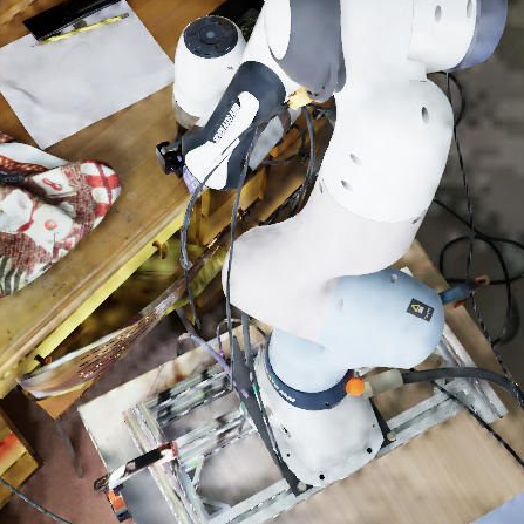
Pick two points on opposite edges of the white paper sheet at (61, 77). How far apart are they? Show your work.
Real size: about 27.8 cm
Edges: (9, 104), (149, 33)
Size in the image = sqrt((149 - 9)^2 + (104 - 33)^2) = 157 px
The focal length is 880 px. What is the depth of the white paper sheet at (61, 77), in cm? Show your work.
Distance = focal length * real size / size in the image = 880 * 27.8 / 157 = 155.8 cm
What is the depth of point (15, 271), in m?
1.344
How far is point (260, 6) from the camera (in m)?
1.581
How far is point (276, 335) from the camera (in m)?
1.095
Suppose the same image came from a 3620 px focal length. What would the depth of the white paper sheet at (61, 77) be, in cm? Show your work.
Distance = focal length * real size / size in the image = 3620 * 27.8 / 157 = 641.0 cm
